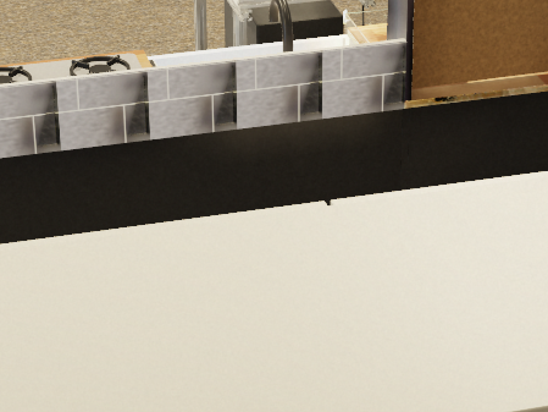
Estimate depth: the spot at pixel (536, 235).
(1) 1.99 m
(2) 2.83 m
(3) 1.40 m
1
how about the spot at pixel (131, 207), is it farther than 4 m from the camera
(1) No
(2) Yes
1
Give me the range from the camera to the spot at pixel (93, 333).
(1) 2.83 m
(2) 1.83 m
2
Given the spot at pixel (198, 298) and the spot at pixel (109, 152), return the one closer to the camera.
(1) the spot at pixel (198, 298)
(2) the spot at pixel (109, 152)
1
